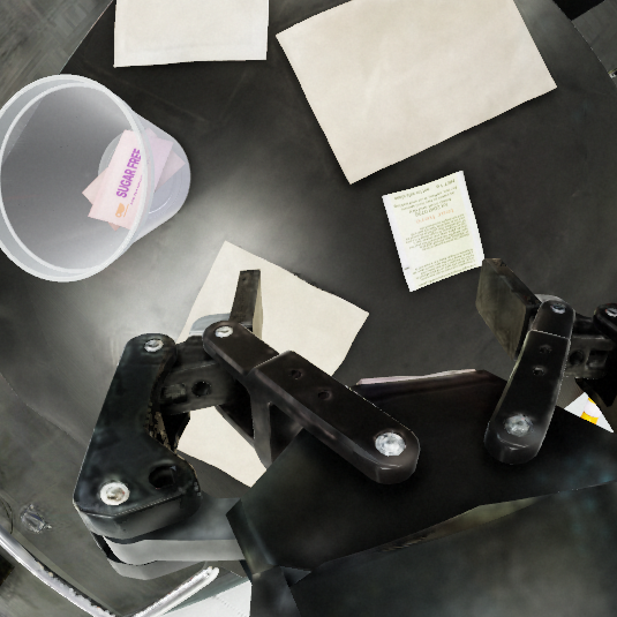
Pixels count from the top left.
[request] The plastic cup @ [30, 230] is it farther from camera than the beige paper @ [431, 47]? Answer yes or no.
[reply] No
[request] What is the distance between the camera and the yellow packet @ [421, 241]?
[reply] 277 millimeters
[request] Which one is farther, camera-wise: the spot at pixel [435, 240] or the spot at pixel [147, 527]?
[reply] The spot at pixel [435, 240]
